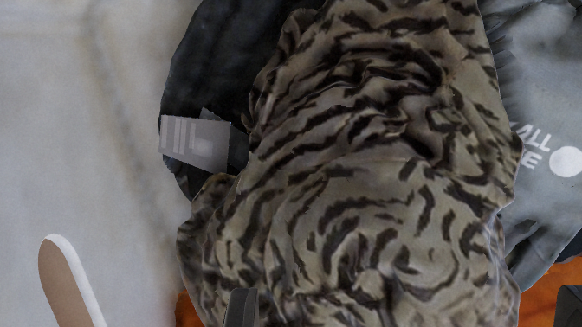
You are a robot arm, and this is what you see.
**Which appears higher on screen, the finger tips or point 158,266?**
In the shot, point 158,266 appears higher than the finger tips.

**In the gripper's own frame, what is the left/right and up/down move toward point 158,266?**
In the gripper's frame, pointing the fingers straight at point 158,266 calls for a shift of 9.4 centimetres to the left and 4.7 centimetres down.

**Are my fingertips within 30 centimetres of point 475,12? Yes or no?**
yes

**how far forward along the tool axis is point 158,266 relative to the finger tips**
To be level with point 158,266, the gripper must still advance 14.6 centimetres.

